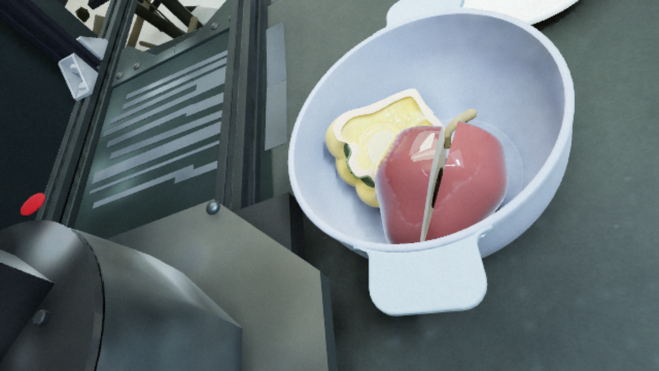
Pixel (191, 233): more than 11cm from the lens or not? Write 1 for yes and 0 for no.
1
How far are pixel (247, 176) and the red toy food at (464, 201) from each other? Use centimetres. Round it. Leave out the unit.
14
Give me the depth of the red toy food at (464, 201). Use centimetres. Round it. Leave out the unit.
18
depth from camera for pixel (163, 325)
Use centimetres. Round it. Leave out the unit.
16
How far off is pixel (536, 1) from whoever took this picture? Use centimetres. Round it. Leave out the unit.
26
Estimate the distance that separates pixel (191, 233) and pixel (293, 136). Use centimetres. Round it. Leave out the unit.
8
